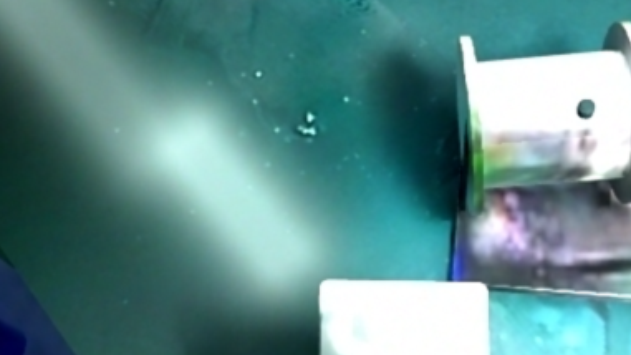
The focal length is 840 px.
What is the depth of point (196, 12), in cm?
35.8
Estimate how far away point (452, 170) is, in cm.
32.0
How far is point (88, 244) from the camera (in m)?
0.321
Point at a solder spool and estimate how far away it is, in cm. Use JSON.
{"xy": [565, 165], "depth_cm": 26.5}
